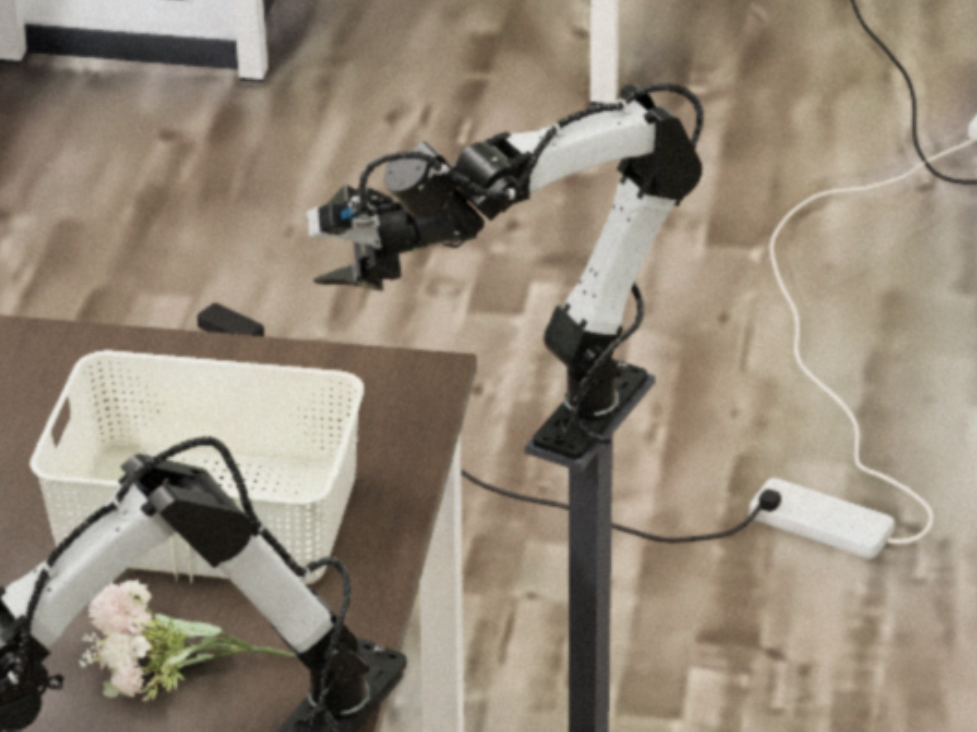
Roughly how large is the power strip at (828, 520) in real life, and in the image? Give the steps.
Physical size ≈ 22.6 cm
Edges: (755, 496), (888, 540)
Size in the image = √((888 − 755)² + (540 − 496)²) = 140 px
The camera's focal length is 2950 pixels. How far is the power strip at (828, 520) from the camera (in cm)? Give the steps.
Distance = focal length × physical size / size in the image = 2950 × 22.6 / 140 = 476.2 cm
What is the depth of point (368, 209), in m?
3.426
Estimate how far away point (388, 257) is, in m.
3.518
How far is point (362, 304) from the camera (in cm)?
532.8
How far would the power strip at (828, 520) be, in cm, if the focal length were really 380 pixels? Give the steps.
Distance = focal length × physical size / size in the image = 380 × 22.6 / 140 = 61.3 cm
